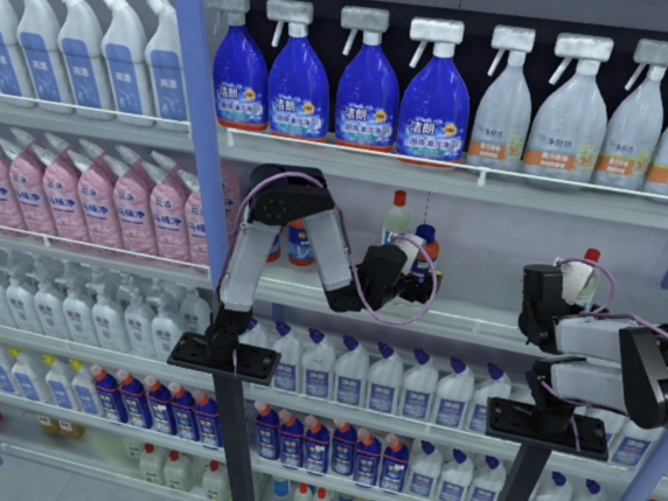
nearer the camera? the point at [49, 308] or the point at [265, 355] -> point at [265, 355]
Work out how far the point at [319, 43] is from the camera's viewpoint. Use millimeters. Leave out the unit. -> 1056
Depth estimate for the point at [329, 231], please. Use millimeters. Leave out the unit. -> 963
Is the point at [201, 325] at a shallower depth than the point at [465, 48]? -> no
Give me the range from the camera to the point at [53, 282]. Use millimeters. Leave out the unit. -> 1640
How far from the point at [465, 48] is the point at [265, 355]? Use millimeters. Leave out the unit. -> 670
